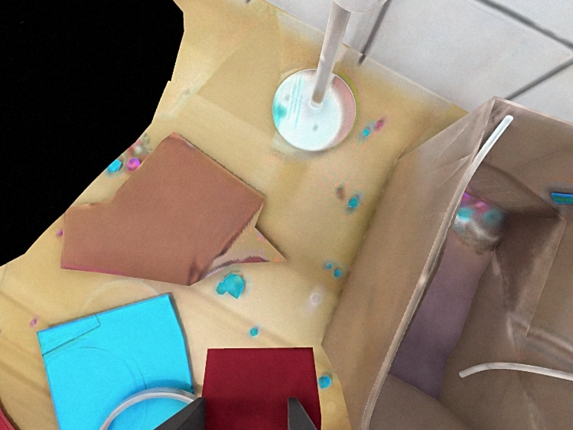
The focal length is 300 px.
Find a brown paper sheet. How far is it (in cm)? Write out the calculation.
Pixel: (190, 194)
Edges: (62, 239), (254, 190)
Apparent span = √((254 − 62)² + (239 − 190)²) = 198 px
Real span ≈ 14.0 cm
Distance = focal length × real span ÷ apparent span = 300 × 14.0 ÷ 198 = 21.2 cm
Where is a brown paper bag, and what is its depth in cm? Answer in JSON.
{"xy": [522, 322], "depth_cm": 15.8}
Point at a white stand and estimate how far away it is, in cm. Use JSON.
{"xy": [303, 117], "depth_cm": 22.2}
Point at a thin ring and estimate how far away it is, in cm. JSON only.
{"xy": [177, 393], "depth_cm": 19.9}
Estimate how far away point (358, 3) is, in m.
0.096
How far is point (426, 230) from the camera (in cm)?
14.0
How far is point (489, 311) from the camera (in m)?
0.189
